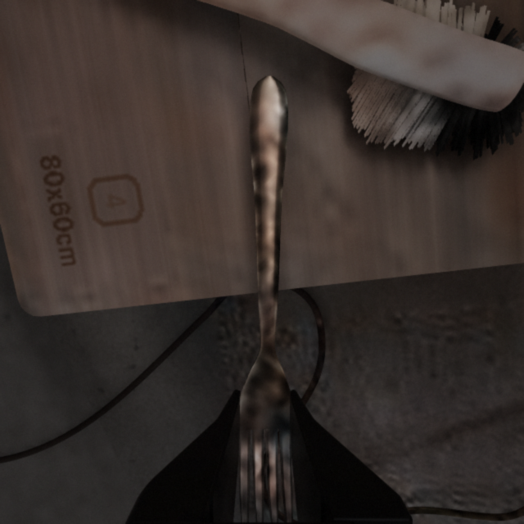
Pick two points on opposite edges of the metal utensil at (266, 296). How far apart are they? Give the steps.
Actual size ≈ 16.0 cm
Endpoints: (266, 76), (266, 437)
Size in the image = 437 - 76 = 361 px
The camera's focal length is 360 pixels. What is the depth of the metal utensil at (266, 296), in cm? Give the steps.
Distance = focal length · actual size / size in the image = 360 · 16.0 / 361 = 16.0 cm
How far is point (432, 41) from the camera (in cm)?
15.2
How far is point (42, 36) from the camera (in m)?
0.182
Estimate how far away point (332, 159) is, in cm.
19.0
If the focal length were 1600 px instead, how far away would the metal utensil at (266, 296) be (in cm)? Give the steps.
Distance = focal length · actual size / size in the image = 1600 · 16.0 / 361 = 70.9 cm
